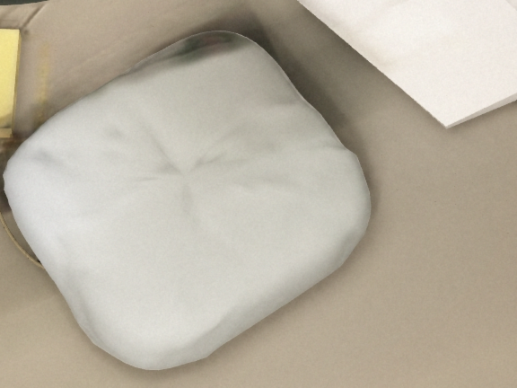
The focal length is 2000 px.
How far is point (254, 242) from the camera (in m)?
1.635
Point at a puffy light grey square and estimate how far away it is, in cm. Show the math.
Location: (190, 190)
Edges: (56, 285), (317, 110)
Apparent size = sqrt((317 - 56)**2 + (285 - 110)**2) = 314 px
Physical size ~ 26.6 cm
Distance from the camera = focal length * physical size / apparent size = 2000 * 26.6 / 314 = 169.4 cm
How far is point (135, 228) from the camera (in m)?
1.643
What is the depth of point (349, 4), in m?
1.782
